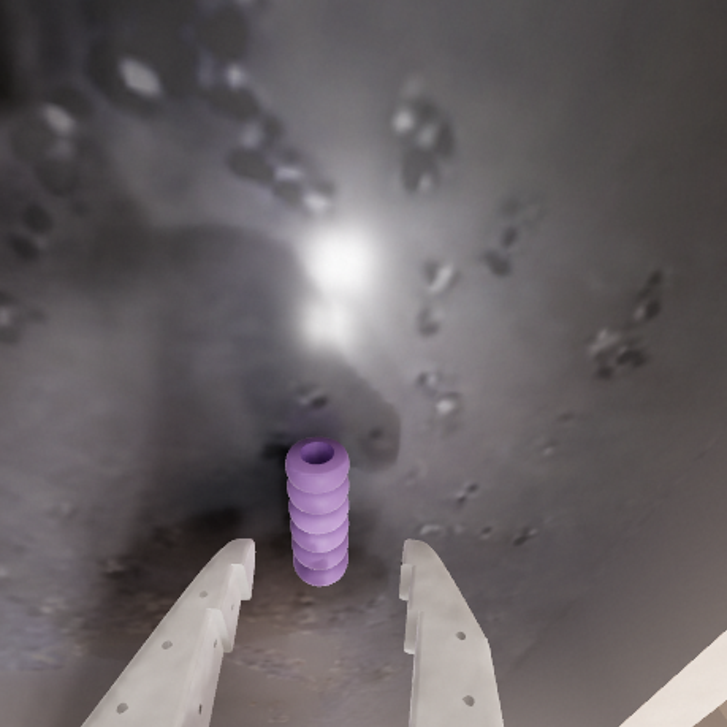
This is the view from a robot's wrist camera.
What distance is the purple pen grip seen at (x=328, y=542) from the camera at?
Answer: 11 cm
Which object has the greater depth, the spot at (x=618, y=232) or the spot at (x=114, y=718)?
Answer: The spot at (x=618, y=232)
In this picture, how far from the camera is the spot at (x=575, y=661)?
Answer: 19 cm
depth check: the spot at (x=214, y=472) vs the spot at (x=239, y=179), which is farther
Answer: The spot at (x=214, y=472)
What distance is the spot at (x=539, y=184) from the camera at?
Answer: 9 cm
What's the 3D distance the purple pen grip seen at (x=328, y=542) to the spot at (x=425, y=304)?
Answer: 6 cm
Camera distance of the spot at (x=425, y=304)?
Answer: 9 cm
